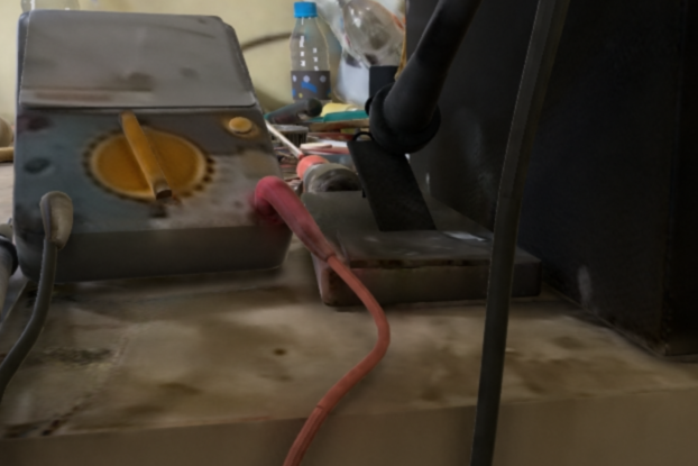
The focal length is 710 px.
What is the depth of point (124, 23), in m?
0.331
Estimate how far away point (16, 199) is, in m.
0.247
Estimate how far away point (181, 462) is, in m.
0.165
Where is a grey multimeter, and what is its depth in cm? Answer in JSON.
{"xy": [178, 98], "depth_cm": 30.3}
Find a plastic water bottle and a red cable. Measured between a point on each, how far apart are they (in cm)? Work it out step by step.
Plastic water bottle: pixel (311, 75), depth ≈ 89.9 cm
Red cable: pixel (385, 339), depth ≈ 19.4 cm
Difference across the image ≈ 25.6 cm
Depth difference = 89.9 − 19.4 = 70.5 cm
Total distance = √(difference across the image² + depth difference²) = √(25.6² + 70.5²) = 75.0 cm
